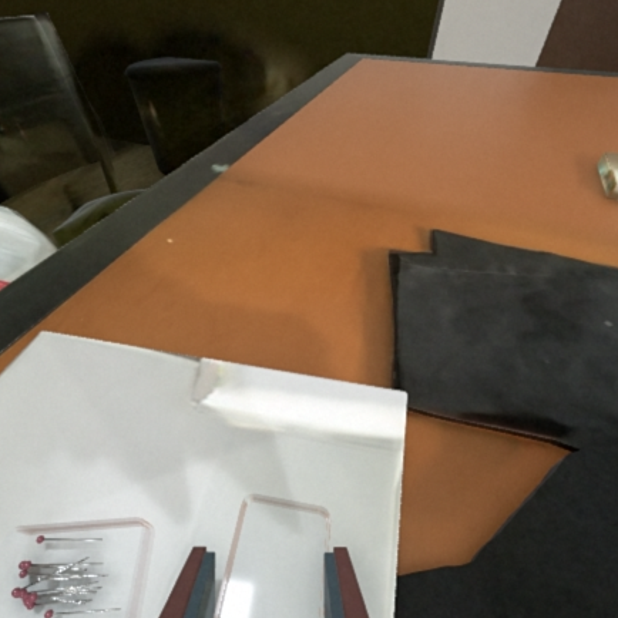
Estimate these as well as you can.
How far is point (36,499) from where the picture was taken (centimetres)? Reply in plain English.
About 14.9 centimeters from the camera.
Depth estimate for point (212,570), please. Use centimetres. Reply in plain English.
Point (212,570) sits about 11.2 centimeters away.
Does the camera see point (590,355) from a shorter distance than the lid at (257,593)?
No.
please estimate depth for point (466,360)
Use centimetres. Reply in plain English.
26.6 centimeters from the camera.
The small pin box at (6,597) — depth (centimetres)? Reply in plain English.
12.6 centimeters from the camera.
What's the distance from my viewpoint to point (425,607) (centimetres)? Reply in plain English.
Estimated at 17.3 centimeters.
In this image, which is closer: point (182,198) or point (76,513)? Reply in plain English.
point (76,513)
